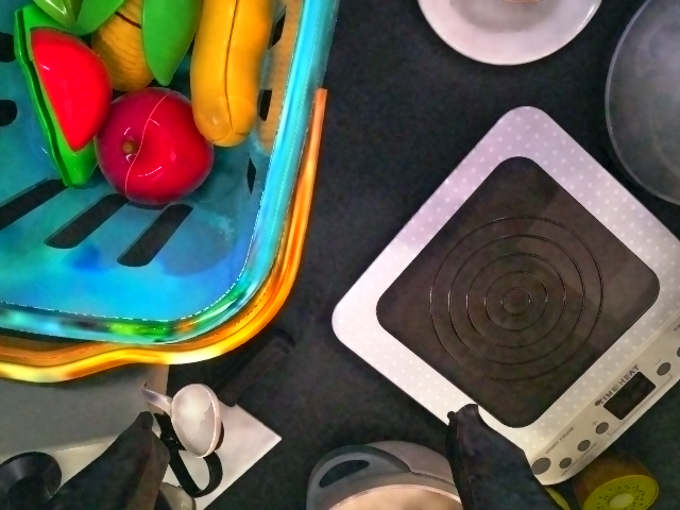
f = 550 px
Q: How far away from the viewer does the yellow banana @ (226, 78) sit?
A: It's roughly 25.1 cm from the lens.
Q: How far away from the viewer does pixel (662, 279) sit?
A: It's roughly 28.7 cm from the lens.
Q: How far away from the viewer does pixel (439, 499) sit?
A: It's roughly 35.1 cm from the lens.
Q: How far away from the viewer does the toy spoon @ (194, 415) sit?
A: It's roughly 25.6 cm from the lens.
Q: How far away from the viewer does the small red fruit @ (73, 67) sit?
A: It's roughly 22.3 cm from the lens.
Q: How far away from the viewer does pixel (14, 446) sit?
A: It's roughly 20.2 cm from the lens.
